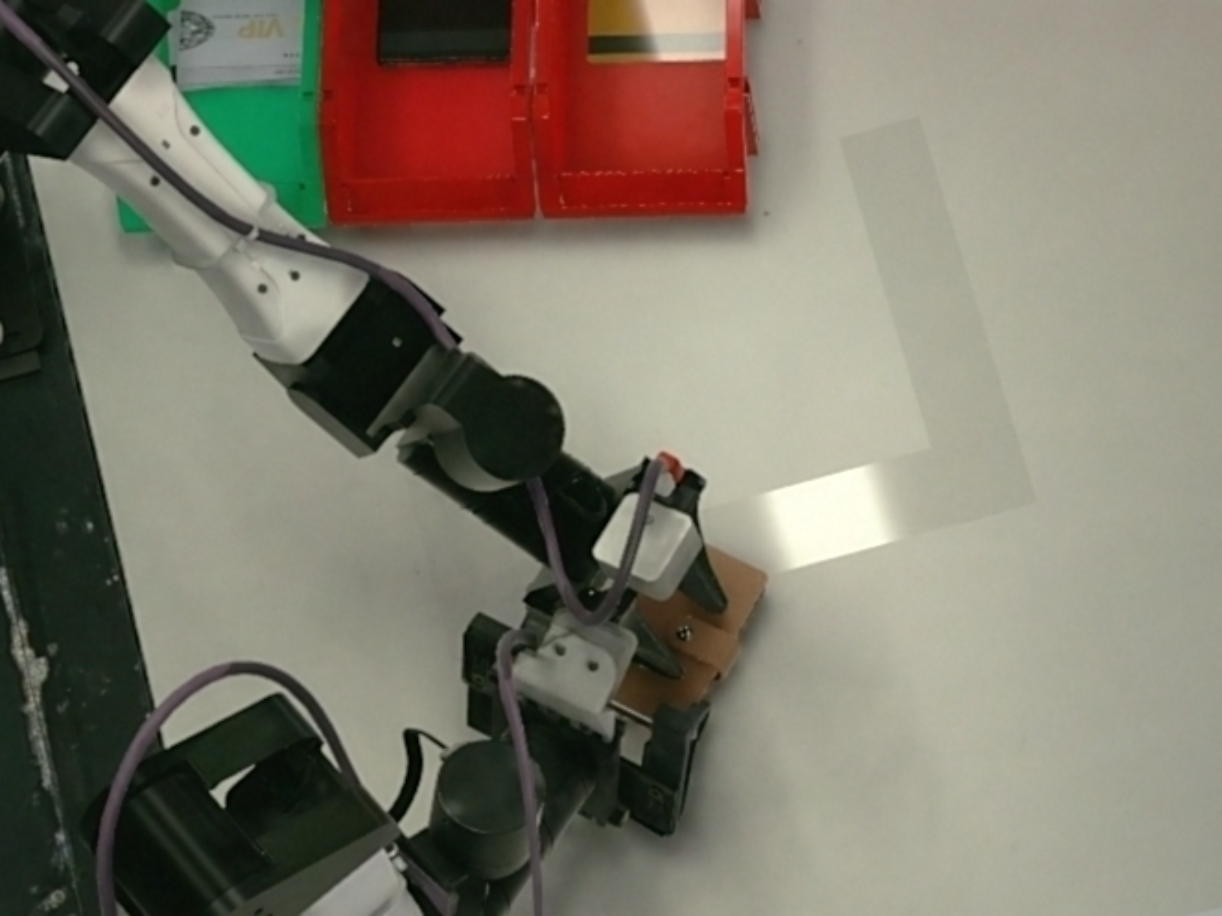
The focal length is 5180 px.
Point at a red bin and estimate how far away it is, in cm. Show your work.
Location: (581, 131)
Edge pixels: (532, 109), (755, 109)
Span in the image = 755 - 532 = 223 px
True span ≈ 12.7 cm
Depth = focal length · true span / span in the image = 5180 · 12.7 / 223 = 295.0 cm
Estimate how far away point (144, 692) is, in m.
2.92
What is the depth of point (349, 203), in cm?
300.9
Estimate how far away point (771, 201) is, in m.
2.98
